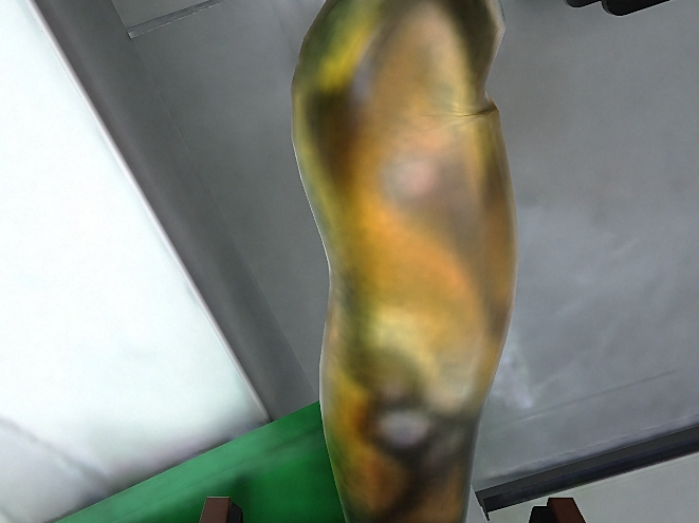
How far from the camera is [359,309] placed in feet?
0.309

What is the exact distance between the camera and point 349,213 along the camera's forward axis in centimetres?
8.7

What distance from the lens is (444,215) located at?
0.282 ft

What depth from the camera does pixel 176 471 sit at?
145 millimetres

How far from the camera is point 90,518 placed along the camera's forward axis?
147mm

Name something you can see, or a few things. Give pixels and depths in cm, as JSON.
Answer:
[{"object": "cleaver", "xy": [420, 228], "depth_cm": 8.6}]

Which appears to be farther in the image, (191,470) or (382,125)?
(191,470)

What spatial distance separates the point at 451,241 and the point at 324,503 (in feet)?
0.248

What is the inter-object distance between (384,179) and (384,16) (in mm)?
19

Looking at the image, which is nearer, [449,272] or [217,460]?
[449,272]

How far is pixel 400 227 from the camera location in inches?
3.40

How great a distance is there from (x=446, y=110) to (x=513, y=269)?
2.7 centimetres

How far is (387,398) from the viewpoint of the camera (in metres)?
0.099

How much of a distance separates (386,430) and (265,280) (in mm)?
193

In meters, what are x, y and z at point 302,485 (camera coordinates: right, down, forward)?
(-0.010, 0.047, 0.134)

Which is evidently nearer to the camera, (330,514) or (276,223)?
(330,514)

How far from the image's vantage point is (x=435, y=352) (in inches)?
3.75

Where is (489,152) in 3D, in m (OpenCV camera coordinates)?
(0.018, -0.014, 0.085)
